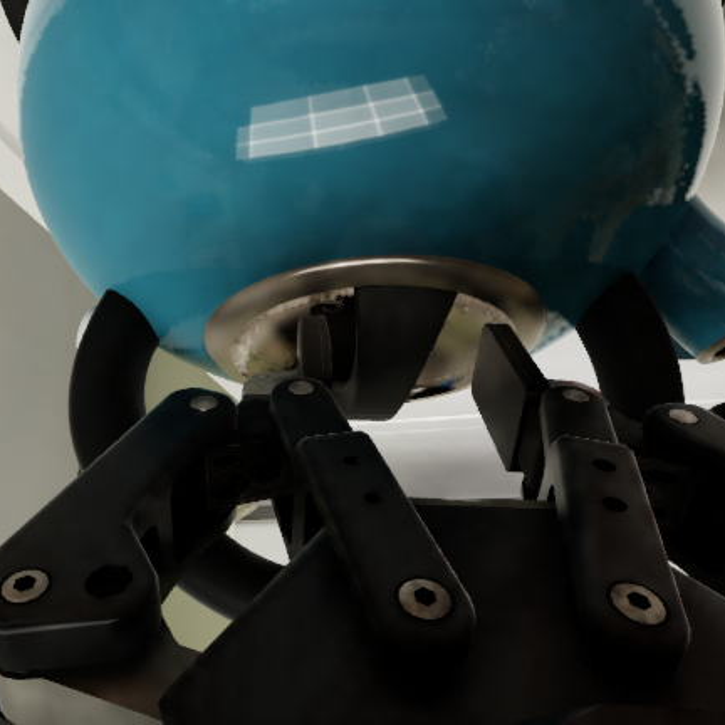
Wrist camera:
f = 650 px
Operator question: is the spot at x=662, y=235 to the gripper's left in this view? No.
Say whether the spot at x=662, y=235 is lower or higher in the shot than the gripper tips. Higher.
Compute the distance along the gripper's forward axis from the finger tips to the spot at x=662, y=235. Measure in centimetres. ~1.2 centimetres.
